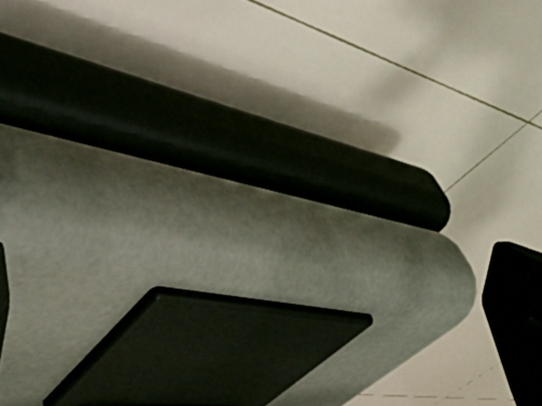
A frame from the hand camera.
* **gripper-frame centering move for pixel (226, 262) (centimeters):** right 1.9 and down 18.1
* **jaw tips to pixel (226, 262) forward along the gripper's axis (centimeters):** 25.2
